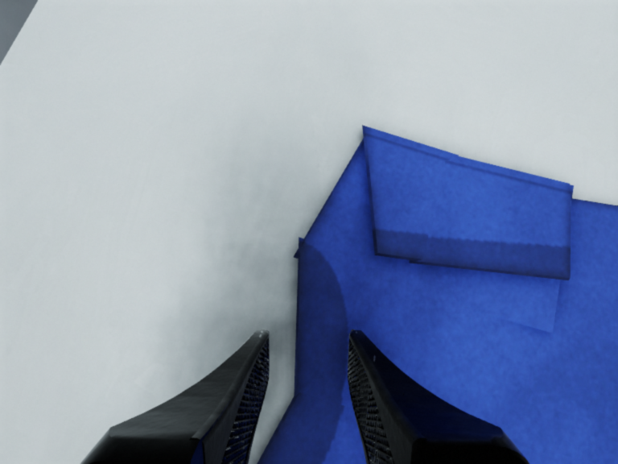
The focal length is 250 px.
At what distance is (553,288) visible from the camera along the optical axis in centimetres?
13.4

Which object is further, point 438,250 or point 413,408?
point 438,250

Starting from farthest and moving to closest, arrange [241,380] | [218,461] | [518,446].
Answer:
[518,446], [241,380], [218,461]

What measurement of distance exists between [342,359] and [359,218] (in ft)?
0.248

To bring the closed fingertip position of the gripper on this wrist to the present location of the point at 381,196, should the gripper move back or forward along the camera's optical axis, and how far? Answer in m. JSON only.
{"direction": "forward", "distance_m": 0.024}

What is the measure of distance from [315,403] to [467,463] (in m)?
0.098

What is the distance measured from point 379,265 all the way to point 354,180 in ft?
0.164

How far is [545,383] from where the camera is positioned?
5.13 inches

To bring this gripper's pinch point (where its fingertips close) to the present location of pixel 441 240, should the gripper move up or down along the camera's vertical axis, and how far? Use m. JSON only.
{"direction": "up", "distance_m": 0.049}

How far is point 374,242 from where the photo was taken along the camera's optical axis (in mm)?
138

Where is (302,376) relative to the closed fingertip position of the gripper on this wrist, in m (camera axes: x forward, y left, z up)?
(0.014, 0.003, -0.021)

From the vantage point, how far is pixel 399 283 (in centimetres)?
13.8

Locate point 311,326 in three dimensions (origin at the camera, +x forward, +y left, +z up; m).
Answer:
(0.134, -0.001, -0.050)

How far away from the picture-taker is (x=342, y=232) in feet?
0.464

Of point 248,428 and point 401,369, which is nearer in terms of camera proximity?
point 248,428

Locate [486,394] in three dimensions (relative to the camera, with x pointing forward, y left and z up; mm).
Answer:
(130, -91, -83)

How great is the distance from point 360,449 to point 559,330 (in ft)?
0.398

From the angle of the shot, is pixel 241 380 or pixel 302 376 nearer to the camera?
pixel 241 380

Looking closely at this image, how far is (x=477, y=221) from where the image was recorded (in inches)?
5.39

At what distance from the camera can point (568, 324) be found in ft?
0.442

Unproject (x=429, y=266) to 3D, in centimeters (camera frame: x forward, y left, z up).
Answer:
(13.9, -6.6, -1.9)

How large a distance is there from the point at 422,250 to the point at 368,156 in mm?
60

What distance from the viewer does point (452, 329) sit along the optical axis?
5.28 inches

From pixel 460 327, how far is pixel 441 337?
0.012 meters

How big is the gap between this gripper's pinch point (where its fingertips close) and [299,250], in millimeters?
49

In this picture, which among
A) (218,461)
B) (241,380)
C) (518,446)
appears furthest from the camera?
(518,446)

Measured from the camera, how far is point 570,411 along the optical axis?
0.128 meters
